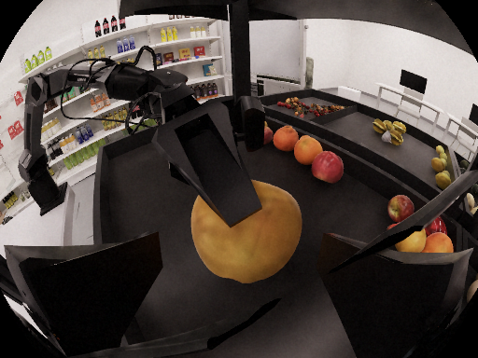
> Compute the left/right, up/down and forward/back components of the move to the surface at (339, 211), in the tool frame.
right 26.3 cm, down 8.5 cm and forward 33.1 cm
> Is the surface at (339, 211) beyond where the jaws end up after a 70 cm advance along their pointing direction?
no
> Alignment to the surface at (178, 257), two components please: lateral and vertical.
left 12.8 cm and down 15.8 cm
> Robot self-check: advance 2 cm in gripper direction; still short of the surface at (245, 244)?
no
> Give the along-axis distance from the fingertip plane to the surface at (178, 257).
24.5 cm
